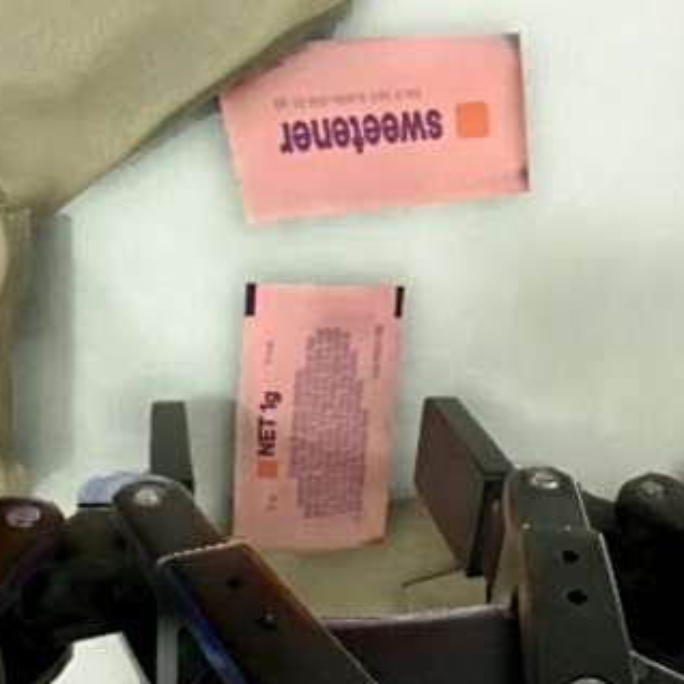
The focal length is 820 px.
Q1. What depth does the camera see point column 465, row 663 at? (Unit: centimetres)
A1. I'd say 9.3 cm.

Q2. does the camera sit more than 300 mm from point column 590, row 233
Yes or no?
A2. No.

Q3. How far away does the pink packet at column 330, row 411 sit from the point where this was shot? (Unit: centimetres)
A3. I'd say 17.9 cm.

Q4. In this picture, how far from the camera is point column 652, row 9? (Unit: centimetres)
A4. Maybe 17.0 cm.

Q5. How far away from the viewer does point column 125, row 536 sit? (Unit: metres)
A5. The depth is 0.111 m.

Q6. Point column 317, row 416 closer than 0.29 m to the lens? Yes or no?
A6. Yes.

